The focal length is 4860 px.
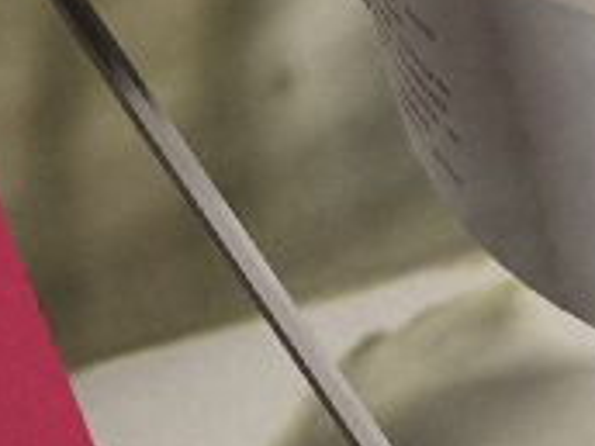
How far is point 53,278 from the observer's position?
2.770 feet

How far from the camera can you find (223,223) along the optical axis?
0.451 meters

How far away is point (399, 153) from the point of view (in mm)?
866

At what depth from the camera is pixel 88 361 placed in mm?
865

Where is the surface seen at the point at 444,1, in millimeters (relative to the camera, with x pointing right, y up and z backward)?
(12, 18, -404)

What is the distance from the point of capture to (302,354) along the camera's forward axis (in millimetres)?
441

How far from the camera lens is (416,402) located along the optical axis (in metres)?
0.920

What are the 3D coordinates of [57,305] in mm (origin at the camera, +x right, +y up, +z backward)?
(-42, -14, -850)

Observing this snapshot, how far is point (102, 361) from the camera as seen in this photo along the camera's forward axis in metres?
0.867

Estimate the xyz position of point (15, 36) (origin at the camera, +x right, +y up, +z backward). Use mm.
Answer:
(-46, 30, -797)

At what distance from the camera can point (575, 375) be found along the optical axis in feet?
3.080

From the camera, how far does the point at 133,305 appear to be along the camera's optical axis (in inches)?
33.85
